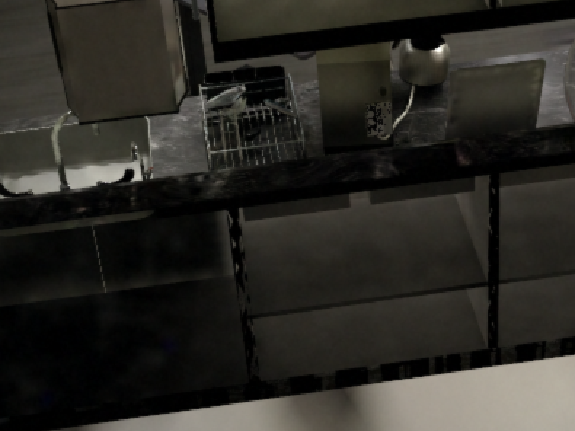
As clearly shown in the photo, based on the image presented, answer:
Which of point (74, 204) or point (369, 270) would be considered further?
point (369, 270)

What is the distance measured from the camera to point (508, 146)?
4143mm

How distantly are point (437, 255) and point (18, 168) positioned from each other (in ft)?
4.608

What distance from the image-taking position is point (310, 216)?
15.728ft

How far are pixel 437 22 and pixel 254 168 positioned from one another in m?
0.682

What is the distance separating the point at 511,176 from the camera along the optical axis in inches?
171.00

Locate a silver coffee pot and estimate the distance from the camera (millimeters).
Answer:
[428,69], 4422 millimeters

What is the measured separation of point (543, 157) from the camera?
163.92 inches

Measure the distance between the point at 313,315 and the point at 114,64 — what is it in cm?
137.0

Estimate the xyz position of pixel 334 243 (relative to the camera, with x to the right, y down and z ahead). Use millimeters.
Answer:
(156, 95, 4659)

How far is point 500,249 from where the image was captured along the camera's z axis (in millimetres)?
4562

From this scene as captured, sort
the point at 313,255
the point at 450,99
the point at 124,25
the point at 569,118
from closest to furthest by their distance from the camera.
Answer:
the point at 124,25 < the point at 450,99 < the point at 569,118 < the point at 313,255

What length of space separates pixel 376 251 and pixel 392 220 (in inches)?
6.86

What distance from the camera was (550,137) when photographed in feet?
13.588

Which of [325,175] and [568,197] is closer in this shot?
[325,175]

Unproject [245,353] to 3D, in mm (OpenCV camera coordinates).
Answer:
(-139, 455, 4614)

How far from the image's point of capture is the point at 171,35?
3845 millimetres

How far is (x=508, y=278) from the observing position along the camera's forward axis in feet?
14.566
